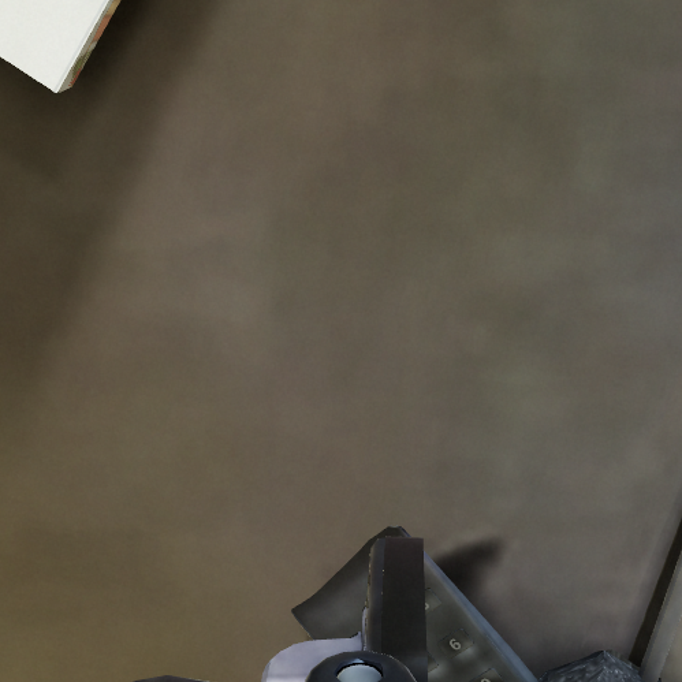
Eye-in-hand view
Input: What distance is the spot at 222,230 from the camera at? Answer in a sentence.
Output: From the viewpoint of this photo, the spot at 222,230 is 0.290 m away.
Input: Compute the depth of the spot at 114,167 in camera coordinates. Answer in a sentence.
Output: The depth of the spot at 114,167 is 0.289 m.
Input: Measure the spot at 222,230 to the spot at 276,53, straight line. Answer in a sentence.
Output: From the spot at 222,230 to the spot at 276,53 it is 0.045 m.
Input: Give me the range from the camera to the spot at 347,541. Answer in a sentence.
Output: Relative to the camera, the spot at 347,541 sits at a depth of 0.316 m.
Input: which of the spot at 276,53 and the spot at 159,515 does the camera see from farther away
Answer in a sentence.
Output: Of the spot at 276,53 and the spot at 159,515, the more distant from the viewpoint is the spot at 159,515.
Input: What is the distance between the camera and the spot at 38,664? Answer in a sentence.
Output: The camera sees the spot at 38,664 at a depth of 0.344 m.
